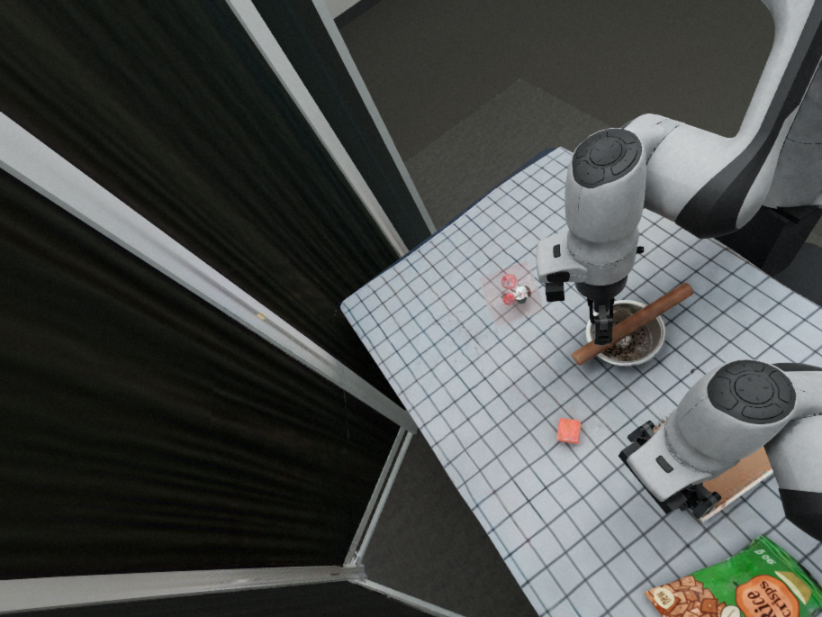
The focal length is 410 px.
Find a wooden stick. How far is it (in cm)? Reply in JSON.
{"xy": [648, 313], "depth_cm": 74.3}
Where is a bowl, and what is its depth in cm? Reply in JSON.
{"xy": [656, 340], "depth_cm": 76.4}
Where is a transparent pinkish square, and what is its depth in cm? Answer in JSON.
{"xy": [514, 296], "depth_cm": 83.2}
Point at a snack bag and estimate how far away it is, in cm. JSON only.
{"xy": [716, 616], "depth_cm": 56.7}
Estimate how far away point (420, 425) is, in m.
0.854
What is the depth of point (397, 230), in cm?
135.9
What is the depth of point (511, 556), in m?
0.698
